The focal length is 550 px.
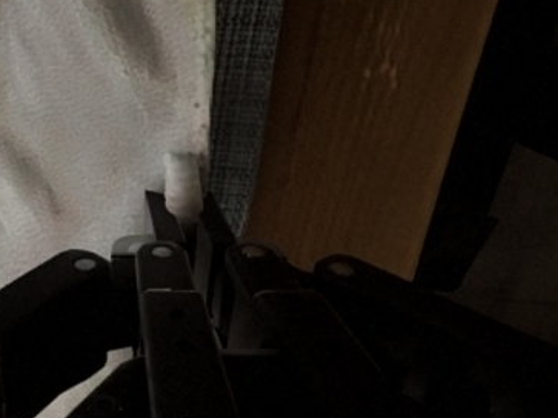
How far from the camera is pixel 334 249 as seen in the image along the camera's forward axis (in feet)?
0.788

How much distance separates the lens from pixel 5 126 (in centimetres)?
15.5

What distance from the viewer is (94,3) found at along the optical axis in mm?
140

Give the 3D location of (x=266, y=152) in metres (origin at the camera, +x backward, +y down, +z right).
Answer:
(-0.215, -0.021, -0.007)

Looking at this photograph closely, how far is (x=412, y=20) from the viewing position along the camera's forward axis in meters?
0.209

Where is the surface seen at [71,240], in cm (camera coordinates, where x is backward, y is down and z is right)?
(-16.9, 1.1, -6.7)

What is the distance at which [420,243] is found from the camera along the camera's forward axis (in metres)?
0.252

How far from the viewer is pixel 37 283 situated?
104mm

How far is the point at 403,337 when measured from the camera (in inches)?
5.31

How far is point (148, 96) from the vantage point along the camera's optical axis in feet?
0.506

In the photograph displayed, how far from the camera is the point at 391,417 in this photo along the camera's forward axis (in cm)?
8.7

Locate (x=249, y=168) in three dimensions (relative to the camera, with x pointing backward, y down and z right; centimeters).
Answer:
(-21.2, -1.5, -1.3)
